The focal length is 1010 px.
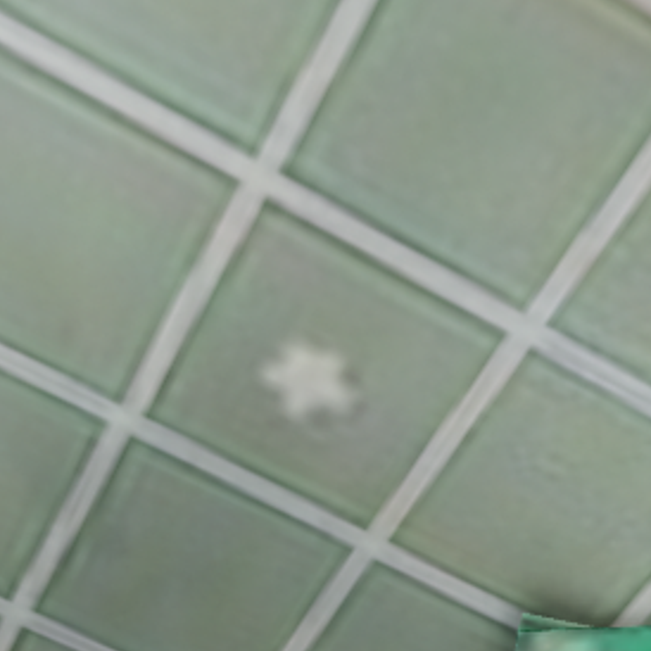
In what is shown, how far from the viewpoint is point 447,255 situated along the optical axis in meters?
0.157

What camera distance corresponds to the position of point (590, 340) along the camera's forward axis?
0.160 metres

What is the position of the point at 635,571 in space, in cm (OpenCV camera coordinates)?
(5.5, 4.4, 17.7)

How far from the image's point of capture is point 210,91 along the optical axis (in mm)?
150

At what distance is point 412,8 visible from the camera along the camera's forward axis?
0.143 metres

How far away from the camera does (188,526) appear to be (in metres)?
0.181

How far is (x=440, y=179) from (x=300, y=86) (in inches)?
0.97

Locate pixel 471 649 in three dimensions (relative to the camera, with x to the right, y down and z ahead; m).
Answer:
(0.028, 0.061, 0.187)

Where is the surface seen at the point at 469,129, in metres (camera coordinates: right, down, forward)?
(0.021, -0.029, 0.149)

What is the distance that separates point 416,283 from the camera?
159 millimetres

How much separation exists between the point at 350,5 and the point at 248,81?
0.018 m

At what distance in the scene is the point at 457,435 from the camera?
0.555 feet

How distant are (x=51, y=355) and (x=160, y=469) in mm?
27

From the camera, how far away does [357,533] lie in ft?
0.586

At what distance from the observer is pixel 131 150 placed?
0.507 ft
